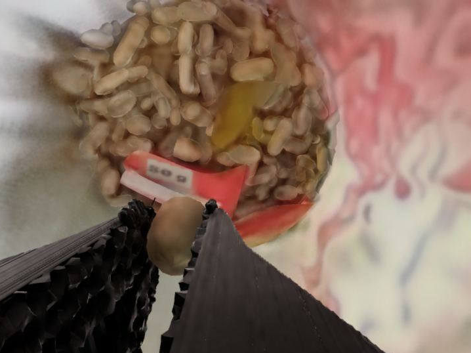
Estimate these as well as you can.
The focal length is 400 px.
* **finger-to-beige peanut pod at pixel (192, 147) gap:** 6 inches.
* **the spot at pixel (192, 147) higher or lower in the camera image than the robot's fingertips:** Higher.
